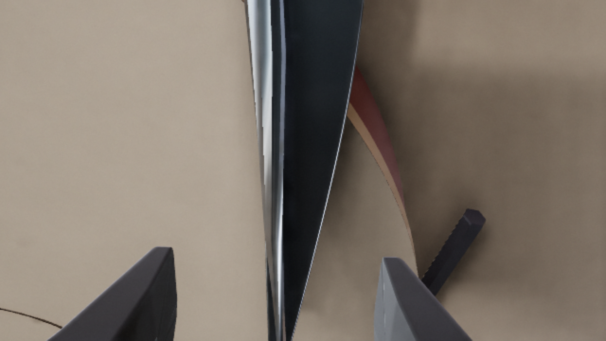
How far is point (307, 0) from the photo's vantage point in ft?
0.38

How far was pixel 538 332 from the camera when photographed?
0.24 meters

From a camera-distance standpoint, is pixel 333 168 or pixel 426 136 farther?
pixel 426 136

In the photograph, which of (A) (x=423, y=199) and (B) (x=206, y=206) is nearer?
(B) (x=206, y=206)

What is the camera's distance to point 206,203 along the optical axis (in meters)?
0.15

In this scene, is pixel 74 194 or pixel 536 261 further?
pixel 536 261

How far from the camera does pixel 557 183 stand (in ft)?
0.62

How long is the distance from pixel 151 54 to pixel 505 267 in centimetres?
13.6

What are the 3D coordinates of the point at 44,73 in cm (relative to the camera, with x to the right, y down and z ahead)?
(-4.7, -1.7, 12.7)

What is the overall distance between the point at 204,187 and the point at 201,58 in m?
0.03

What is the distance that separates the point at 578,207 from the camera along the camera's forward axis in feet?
0.64

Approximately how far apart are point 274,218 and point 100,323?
0.06 metres

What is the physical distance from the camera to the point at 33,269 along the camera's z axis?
168 millimetres

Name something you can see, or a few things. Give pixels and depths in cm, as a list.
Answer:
- black pencil (447, 261): 20.2 cm
- scissors (297, 174): 13.5 cm

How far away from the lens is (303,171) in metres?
0.13

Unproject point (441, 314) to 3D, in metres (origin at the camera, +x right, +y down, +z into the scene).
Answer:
(0.018, 0.018, 0.090)

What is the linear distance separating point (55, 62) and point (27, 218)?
0.149 feet

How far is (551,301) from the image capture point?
22.7 centimetres
